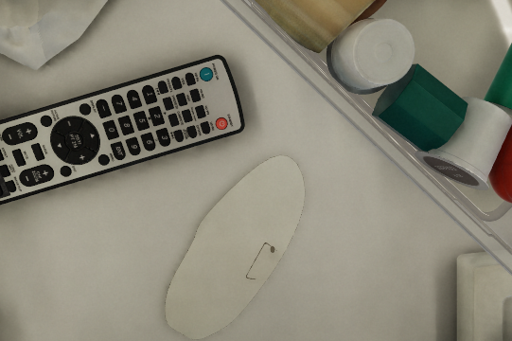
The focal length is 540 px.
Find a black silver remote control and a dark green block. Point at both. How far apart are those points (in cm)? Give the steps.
Black silver remote control: pixel (191, 99), depth ≈ 33.4 cm
Dark green block: pixel (433, 124), depth ≈ 32.6 cm
Offset in the image plane ≈ 14.9 cm
Depth offset = 33.4 − 32.6 = 0.8 cm
Straight-line distance = √(offset in the image plane² + depth offset²) = √(14.9² + 0.8²) = 14.9 cm
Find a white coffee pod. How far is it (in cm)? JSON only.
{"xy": [380, 47], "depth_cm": 30.8}
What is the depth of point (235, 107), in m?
0.34
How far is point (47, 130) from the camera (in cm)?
33.3
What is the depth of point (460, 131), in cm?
33.1
